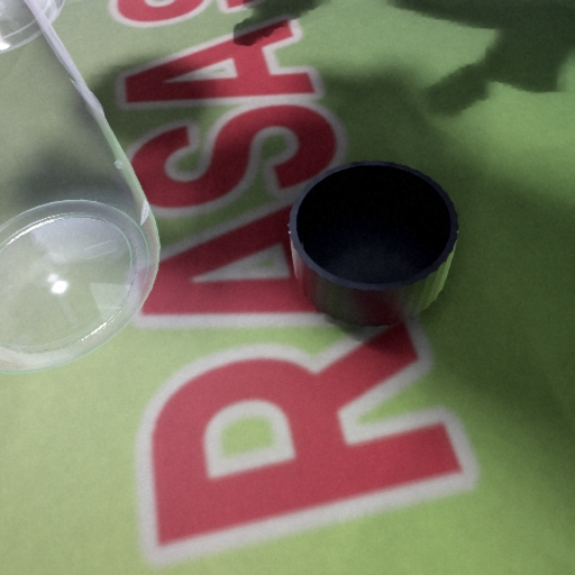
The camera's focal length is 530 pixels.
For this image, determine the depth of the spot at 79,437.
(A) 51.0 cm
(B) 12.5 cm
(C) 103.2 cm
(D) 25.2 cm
(B)
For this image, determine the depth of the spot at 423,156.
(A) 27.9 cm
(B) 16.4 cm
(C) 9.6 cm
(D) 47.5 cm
(B)
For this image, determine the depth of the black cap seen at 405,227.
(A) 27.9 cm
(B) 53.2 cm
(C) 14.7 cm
(C)
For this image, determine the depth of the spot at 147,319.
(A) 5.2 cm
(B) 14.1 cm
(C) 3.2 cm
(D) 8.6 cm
(B)
